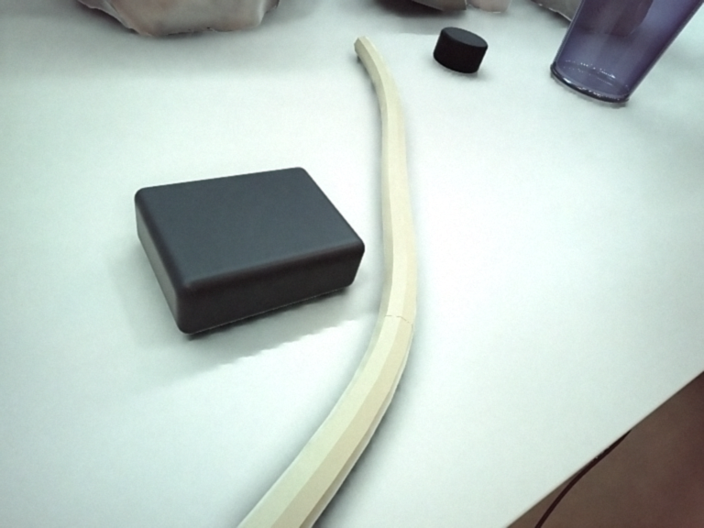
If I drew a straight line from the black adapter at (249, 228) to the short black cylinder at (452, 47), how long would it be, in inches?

8.1

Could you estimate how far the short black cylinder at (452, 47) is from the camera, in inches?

10.5

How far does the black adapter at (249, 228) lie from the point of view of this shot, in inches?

4.4

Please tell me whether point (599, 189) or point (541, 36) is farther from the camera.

point (541, 36)

